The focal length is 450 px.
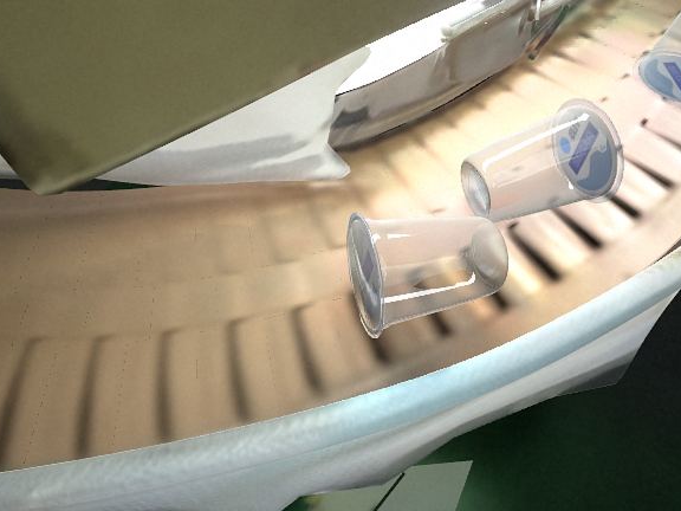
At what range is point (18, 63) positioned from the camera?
0.390ft

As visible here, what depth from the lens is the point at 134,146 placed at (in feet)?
0.47

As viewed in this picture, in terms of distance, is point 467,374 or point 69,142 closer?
point 69,142

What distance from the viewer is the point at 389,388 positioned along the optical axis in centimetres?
20.9

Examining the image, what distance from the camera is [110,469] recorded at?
0.19 meters

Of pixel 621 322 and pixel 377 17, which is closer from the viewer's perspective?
pixel 377 17

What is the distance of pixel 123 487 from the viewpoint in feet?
0.63

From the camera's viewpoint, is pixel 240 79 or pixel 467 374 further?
pixel 467 374

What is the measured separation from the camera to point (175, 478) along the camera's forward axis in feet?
0.63

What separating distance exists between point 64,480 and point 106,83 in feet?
0.54

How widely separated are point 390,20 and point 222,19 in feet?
0.22

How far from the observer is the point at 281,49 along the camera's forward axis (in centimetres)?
15.5

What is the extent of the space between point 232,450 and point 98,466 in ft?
0.19

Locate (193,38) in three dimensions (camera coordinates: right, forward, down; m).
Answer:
(-0.045, 0.138, -0.067)

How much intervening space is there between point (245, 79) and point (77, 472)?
0.579ft

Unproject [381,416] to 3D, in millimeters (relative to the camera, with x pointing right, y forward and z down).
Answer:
(19, 200, 73)

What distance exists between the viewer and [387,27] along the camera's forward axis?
0.17 metres
